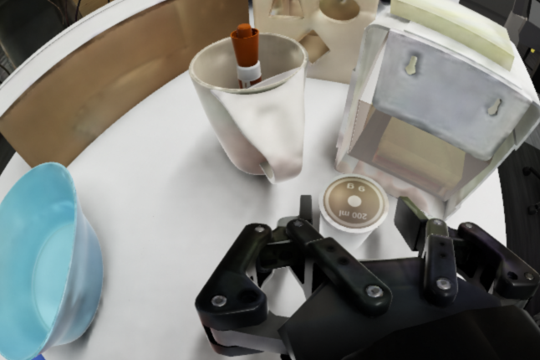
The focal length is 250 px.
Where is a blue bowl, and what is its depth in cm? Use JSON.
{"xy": [37, 277], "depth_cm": 14.2}
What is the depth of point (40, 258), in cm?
15.4
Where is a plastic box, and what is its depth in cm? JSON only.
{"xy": [456, 129], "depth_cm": 12.7}
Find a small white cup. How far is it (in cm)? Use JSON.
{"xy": [358, 206], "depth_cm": 15.6}
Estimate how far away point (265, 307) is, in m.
0.07
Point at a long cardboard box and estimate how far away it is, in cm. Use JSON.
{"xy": [155, 28], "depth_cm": 23.4}
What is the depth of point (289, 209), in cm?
20.6
